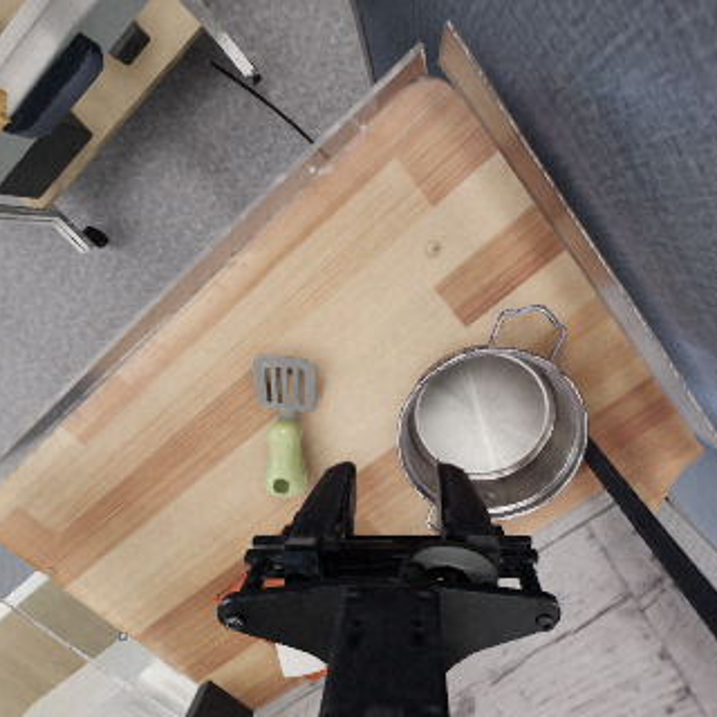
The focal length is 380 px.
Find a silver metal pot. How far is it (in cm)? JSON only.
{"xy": [507, 420], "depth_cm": 22.5}
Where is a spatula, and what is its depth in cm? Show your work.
Location: (287, 453)
Opposite edges: (282, 356), (297, 494)
Apparent span = sqrt((297 - 282)**2 + (494 - 356)**2) = 139 px
True span ~ 8.1 cm
Distance from the camera = focal length * true span / apparent span = 380 * 8.1 / 139 = 22.1 cm
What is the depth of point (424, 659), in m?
0.090
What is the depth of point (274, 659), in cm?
28.4
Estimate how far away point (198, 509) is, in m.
0.246
